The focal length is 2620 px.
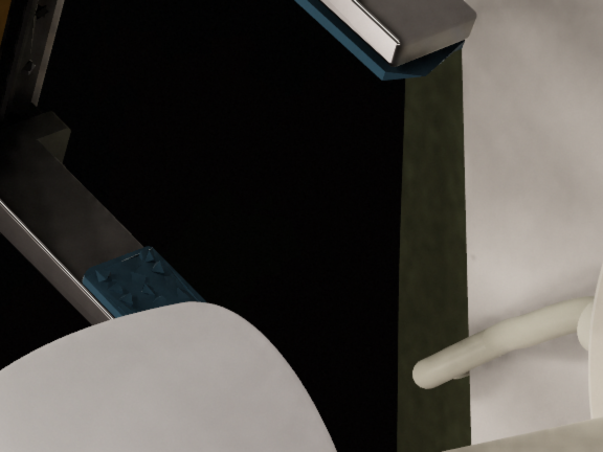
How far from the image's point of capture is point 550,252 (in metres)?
0.583

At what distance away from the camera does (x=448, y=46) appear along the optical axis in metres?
0.453

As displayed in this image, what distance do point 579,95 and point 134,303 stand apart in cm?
11.0

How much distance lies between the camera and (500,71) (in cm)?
59.1

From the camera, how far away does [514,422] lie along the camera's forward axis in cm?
60.5

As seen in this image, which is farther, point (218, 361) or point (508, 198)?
point (508, 198)

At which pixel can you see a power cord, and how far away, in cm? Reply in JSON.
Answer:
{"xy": [467, 349], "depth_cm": 59.8}

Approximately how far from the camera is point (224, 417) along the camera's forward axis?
38.6cm

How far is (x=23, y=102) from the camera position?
563 mm

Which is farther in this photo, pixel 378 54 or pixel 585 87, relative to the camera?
pixel 585 87

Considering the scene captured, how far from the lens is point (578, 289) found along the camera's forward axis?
1.889 ft

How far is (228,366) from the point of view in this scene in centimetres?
39.4

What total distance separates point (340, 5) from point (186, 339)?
0.076m

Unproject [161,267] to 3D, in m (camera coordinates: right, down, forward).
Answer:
(-0.029, 0.008, 0.536)

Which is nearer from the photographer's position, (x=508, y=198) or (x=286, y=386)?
(x=286, y=386)

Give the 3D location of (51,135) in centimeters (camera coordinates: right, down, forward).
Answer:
(-5.3, -1.9, 56.2)

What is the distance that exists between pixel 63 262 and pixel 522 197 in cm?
11.4
